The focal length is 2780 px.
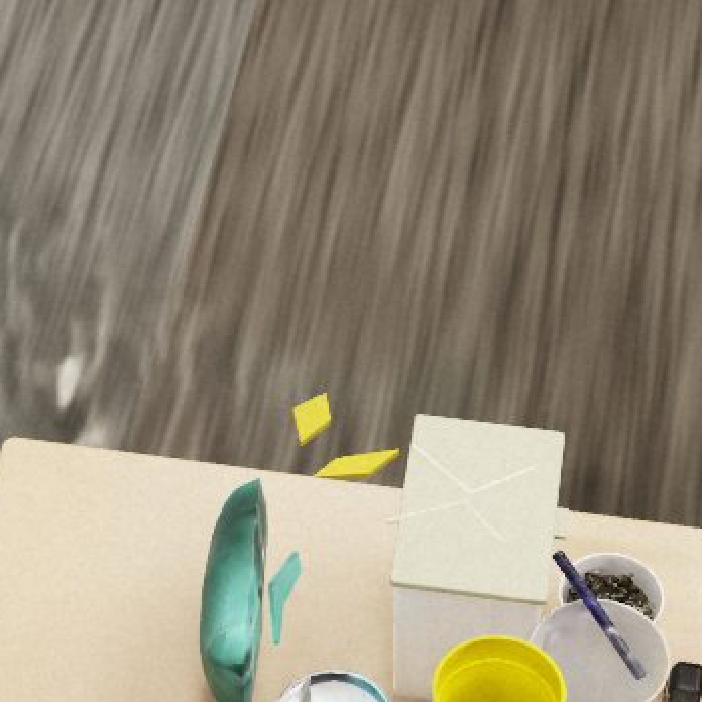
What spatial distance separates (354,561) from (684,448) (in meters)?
1.479

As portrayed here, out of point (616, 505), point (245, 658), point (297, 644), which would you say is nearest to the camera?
point (245, 658)

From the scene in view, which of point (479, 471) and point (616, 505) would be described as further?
point (616, 505)

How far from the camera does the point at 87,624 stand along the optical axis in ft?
6.977

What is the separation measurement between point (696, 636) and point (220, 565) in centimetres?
39.5

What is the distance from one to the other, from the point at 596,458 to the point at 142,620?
1.522 meters

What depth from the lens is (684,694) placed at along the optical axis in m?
2.069

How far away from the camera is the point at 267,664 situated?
2107 millimetres

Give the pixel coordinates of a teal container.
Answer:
(237, 565)

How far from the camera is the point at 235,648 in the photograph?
1.932 m

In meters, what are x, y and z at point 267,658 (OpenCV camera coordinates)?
(-0.064, 0.234, 2.111)

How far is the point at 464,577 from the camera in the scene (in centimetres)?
197.6

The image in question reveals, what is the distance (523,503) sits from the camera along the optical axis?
6.637ft

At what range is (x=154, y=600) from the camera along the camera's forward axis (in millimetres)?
2143

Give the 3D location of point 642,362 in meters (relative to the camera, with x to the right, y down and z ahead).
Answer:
(0.387, 0.015, 3.686)

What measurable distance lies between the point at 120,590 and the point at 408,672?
242 millimetres

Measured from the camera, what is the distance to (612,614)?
201.8 centimetres

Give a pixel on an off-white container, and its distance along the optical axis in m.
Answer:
(485,583), 1.973 m

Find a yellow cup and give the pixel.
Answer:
(479, 678)

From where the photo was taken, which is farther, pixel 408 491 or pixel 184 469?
pixel 184 469

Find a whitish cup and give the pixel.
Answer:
[596,672]
